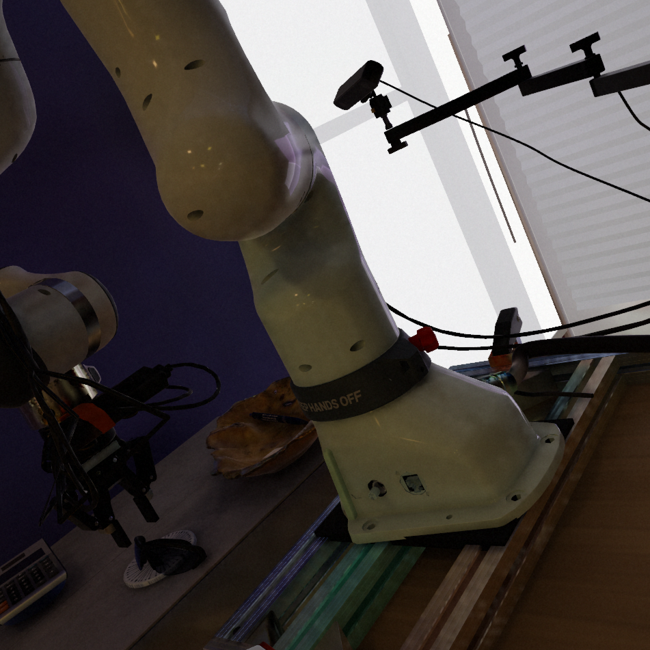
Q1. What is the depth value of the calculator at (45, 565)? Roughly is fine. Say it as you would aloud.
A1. Ninety-seven centimetres.

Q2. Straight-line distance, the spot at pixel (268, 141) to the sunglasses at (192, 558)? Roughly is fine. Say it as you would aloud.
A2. Fifty-seven centimetres.

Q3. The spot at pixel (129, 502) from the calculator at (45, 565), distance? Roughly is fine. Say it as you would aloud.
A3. Twenty-one centimetres.

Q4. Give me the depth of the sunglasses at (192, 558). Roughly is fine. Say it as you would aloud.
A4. Eighty-six centimetres.

